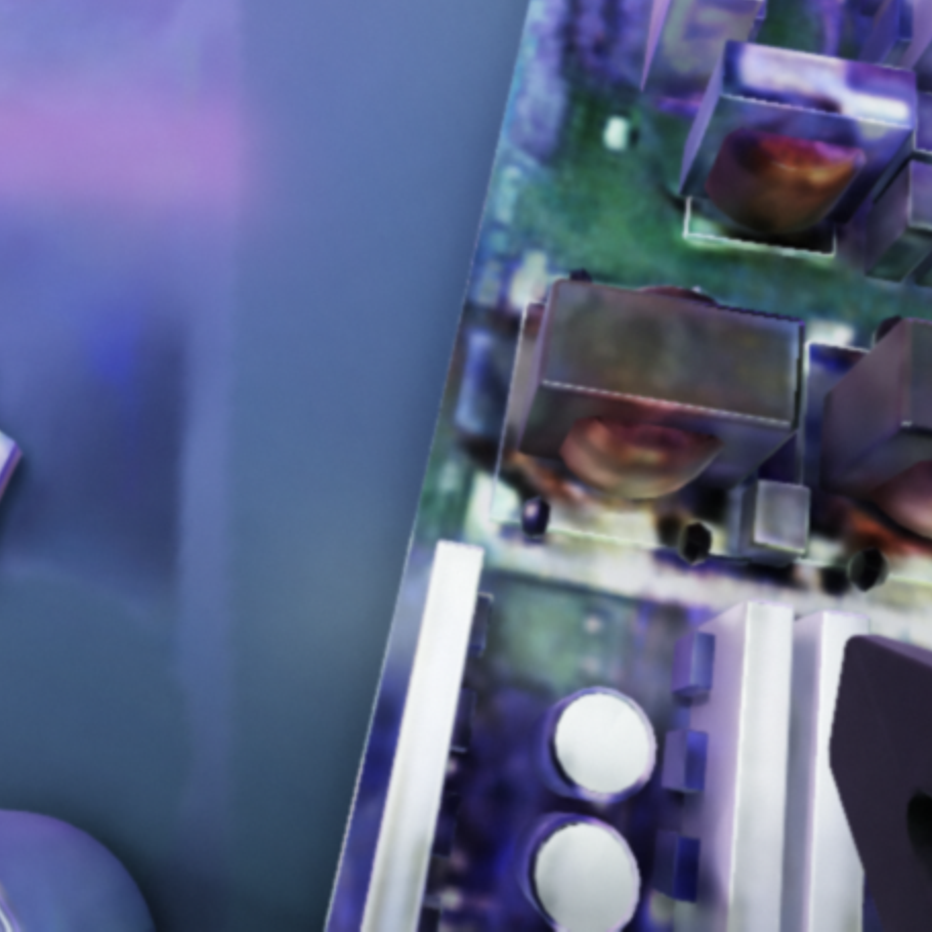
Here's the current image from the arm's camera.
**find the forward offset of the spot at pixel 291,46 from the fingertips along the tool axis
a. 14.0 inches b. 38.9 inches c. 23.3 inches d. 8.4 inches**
d. 8.4 inches

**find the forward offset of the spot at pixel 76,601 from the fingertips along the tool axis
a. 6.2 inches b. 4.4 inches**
b. 4.4 inches

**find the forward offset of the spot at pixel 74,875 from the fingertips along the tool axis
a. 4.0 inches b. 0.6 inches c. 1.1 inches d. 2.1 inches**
d. 2.1 inches

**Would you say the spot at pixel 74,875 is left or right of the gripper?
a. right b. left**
b. left

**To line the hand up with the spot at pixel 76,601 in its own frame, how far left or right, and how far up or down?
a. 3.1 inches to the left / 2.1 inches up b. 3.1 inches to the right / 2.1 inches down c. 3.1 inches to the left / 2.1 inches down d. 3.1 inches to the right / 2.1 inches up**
c. 3.1 inches to the left / 2.1 inches down

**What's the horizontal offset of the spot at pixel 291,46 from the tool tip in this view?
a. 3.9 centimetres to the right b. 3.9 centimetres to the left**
b. 3.9 centimetres to the left

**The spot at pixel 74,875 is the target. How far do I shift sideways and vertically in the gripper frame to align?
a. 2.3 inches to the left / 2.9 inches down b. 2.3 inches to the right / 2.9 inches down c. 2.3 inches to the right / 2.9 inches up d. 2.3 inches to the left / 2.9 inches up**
a. 2.3 inches to the left / 2.9 inches down

